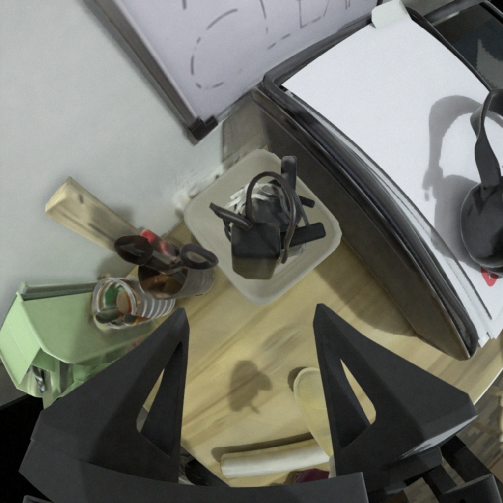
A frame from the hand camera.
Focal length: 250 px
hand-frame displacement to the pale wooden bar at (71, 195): left by 12.8 cm, then up by 4.0 cm, then forward by 7.3 cm
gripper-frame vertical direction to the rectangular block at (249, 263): down
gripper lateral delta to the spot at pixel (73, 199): left by 12.8 cm
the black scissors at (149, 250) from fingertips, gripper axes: left by 9.0 cm, then down by 3.0 cm, then forward by 11.0 cm
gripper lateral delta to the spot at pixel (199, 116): left by 4.3 cm
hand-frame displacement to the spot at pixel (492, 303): right by 22.8 cm, then down by 4.1 cm, then forward by 2.1 cm
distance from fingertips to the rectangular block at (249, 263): 11.2 cm
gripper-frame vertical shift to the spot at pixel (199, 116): up by 8.1 cm
